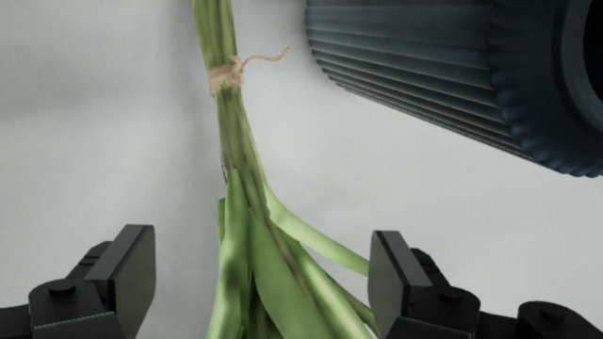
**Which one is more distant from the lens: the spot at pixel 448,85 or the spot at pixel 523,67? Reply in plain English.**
The spot at pixel 448,85 is the farther one.

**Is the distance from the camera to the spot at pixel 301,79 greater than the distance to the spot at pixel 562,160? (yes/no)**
yes

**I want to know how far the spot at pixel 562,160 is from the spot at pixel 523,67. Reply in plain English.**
Estimated: 36mm.

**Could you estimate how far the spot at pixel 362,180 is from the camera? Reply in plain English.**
362mm or so.

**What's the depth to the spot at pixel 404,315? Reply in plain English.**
The depth is 121mm.

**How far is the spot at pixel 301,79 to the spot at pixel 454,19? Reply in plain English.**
They're about 169mm apart.

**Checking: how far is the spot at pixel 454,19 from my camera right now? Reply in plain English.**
171mm from the camera.

